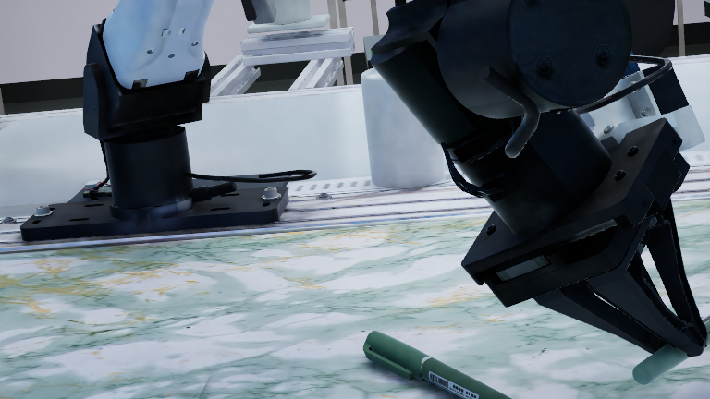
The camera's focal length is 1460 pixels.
The 3D distance between the surface at 660,269 and the surface at 193,62 comes to 44.8 cm.
The 3D distance between the surface at 230,153 and the dark green pen cap at 392,348 comes to 59.7 cm.
The 3D distance between the surface at 566,212 and the surface at 329,234 comes to 41.8 cm.
The 3D distance between the surface at 180,368 and the surface at 529,204 comes to 25.6 cm.
Out of the dark green pen cap at 392,348 and the surface at 230,153, closest to the camera is the dark green pen cap at 392,348.
The surface at 193,62 is at a depth of 103.0 cm.
